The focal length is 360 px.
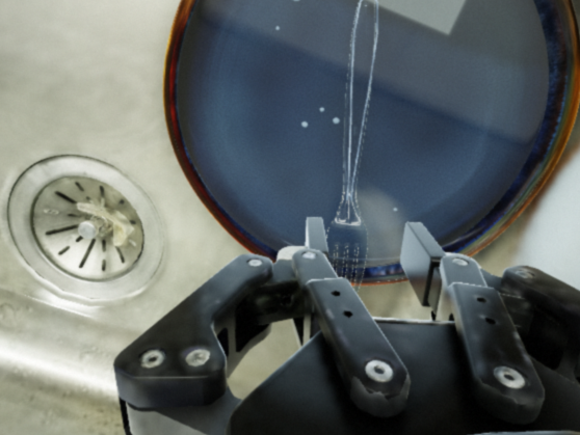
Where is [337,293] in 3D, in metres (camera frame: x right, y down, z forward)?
(0.013, 0.020, 0.097)

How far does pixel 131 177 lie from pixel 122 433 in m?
0.191

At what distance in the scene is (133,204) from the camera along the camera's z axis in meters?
0.262

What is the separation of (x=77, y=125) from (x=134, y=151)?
40 millimetres

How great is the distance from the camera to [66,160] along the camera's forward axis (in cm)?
25.2

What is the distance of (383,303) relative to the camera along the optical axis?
10.78 inches

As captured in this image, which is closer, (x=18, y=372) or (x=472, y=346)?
(x=472, y=346)

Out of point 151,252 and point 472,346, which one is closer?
point 472,346

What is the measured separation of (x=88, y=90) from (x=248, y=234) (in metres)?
0.138

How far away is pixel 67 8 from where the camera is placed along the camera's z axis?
0.213 meters

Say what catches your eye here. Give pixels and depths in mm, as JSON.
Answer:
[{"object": "sink strainer", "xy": [100, 243], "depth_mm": 292}, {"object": "clear fork", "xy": [351, 234], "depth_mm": 216}]

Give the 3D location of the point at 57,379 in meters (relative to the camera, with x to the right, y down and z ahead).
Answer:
(-0.184, 0.128, 0.288)

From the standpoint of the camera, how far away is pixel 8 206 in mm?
266

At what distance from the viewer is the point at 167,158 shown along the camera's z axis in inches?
9.62

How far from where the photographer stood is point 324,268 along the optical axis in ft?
0.382

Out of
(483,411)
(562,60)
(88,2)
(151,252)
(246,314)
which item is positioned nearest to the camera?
(483,411)

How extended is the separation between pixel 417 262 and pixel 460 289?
4.8 cm

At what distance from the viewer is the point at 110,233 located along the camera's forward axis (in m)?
0.291
